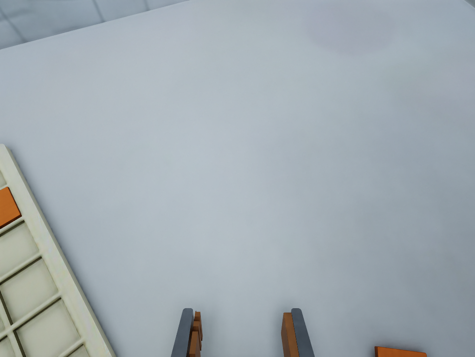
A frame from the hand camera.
Only counting the approach direction, point (x=58, y=314) is forward of the fingertip plane by 26 mm.
Only counting the approach direction, point (x=48, y=356) is forward of the fingertip plane by 10 mm.
Only counting the approach direction, point (x=23, y=209) is forward of the fingertip plane by 75 mm.
To center on point (x=23, y=209), the arm must translate left.
With the gripper as reference, point (x=58, y=314) sits to the left.
For the arm to point straight at point (x=48, y=356), its up/down shift in the gripper's own frame is 43 mm down.
For alignment with point (x=48, y=356), the direction of travel is left.
